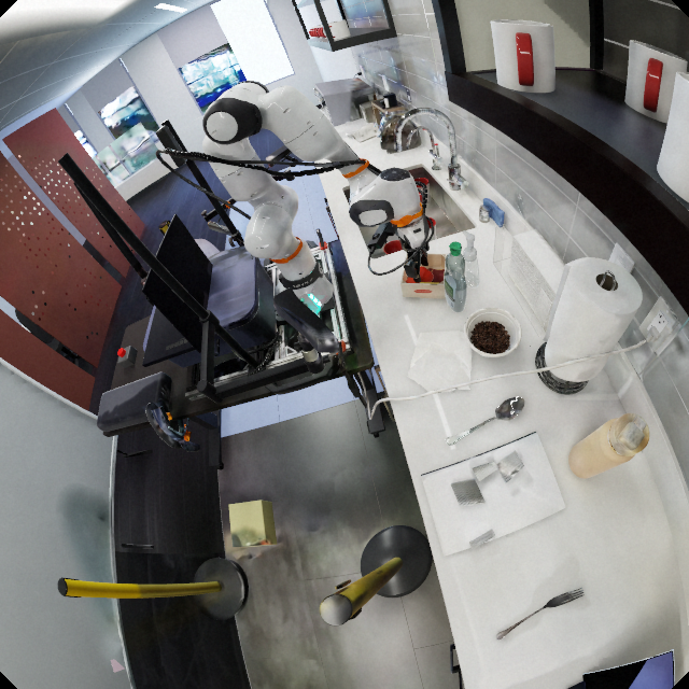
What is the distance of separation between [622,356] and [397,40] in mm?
1609

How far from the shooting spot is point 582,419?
0.646 m

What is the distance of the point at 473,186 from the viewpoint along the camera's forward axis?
1150mm

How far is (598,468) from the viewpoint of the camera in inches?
19.24

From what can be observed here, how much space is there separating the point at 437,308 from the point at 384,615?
139.4cm

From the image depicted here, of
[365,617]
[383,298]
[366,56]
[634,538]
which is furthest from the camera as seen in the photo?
[366,56]

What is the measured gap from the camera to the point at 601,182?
19.9cm

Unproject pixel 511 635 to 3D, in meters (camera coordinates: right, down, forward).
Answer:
(0.363, 0.632, 0.442)

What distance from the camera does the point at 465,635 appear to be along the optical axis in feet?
1.562

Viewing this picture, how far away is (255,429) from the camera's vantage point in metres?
1.880

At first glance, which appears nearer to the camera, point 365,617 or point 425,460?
point 425,460

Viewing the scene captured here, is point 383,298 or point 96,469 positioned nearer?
point 383,298

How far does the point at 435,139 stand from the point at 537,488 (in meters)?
1.471

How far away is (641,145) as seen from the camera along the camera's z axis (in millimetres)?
184

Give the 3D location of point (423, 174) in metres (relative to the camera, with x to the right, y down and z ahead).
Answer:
(0.392, -0.840, 1.442)

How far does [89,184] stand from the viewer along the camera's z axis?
414 mm

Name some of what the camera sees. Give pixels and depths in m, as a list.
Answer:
- mug (537, 70): 0.248 m
- white rectangular board (480, 483): 0.652 m
- paper towel roll (594, 328): 0.494 m
- wooden box (426, 289): 0.930 m

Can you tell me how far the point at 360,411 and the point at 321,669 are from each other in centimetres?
144.2
